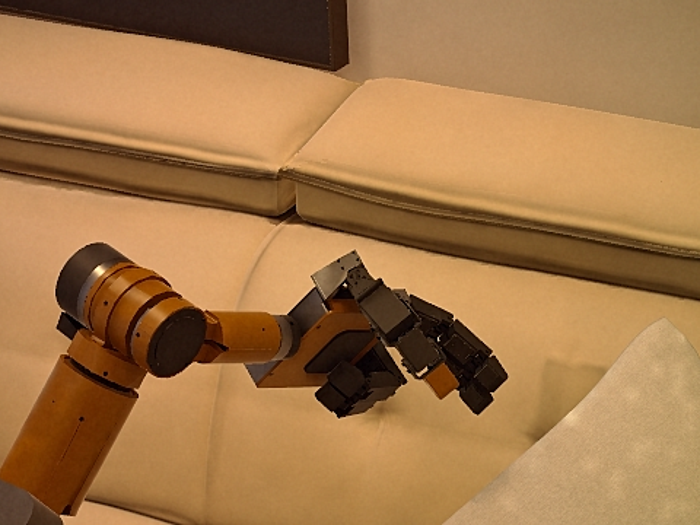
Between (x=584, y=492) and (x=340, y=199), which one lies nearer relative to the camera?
(x=584, y=492)

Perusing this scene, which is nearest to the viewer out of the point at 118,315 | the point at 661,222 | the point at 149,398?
the point at 118,315

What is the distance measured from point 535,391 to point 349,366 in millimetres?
327

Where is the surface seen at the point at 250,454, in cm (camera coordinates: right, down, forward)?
(-11.3, 21.6, 358.2)

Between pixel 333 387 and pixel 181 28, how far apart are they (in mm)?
830

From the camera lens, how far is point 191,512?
3641 mm

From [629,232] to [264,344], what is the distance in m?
0.53

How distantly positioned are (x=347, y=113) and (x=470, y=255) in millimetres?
244

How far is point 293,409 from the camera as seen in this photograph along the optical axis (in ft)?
11.67

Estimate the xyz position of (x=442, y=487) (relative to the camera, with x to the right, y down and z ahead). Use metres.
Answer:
(0.101, 0.246, 3.473)

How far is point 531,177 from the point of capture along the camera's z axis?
3.48 metres

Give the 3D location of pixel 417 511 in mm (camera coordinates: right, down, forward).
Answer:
(74, 273, 3489)

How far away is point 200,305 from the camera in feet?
11.92

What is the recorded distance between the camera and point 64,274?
3.04 m

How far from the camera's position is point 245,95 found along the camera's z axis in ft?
12.25

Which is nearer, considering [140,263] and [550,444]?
[550,444]

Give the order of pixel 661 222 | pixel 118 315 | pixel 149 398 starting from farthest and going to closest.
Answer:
pixel 149 398 > pixel 661 222 > pixel 118 315

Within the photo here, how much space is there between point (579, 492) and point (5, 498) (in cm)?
85.1

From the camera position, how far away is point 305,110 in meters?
3.71

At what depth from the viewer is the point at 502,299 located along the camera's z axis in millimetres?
3483

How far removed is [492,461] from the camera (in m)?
3.45

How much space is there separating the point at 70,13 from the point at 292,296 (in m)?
0.59

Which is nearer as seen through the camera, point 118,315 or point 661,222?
point 118,315
